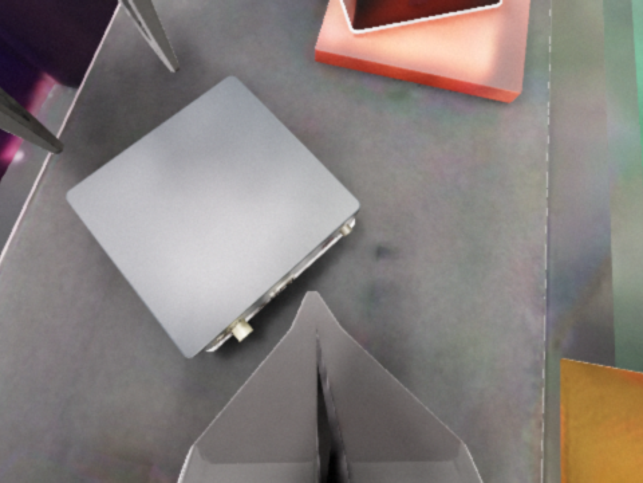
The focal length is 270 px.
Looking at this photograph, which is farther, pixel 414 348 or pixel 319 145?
pixel 319 145

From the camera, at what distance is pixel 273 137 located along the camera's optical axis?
13.7cm

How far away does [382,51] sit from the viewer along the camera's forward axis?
0.177m

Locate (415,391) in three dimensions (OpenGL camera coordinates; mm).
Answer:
(48, -78, -144)

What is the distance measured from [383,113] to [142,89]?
16.0 centimetres

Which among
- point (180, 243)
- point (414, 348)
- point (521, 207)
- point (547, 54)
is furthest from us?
point (547, 54)

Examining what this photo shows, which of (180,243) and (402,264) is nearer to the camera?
(180,243)

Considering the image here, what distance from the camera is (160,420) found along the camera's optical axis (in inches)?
5.21

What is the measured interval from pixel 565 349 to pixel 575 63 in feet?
0.626

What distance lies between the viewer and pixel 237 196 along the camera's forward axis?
130 millimetres

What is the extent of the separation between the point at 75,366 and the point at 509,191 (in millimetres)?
265

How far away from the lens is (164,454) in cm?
12.9

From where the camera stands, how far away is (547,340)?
154 millimetres

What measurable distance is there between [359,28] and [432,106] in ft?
0.224

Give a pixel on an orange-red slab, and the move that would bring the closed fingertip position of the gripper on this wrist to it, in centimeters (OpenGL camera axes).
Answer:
(478, 63), offset (10.5, 14.0, -6.3)

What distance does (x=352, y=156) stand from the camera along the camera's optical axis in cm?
17.1

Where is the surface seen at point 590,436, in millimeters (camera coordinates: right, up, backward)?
(123, -90, -131)

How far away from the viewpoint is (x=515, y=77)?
17.8 centimetres
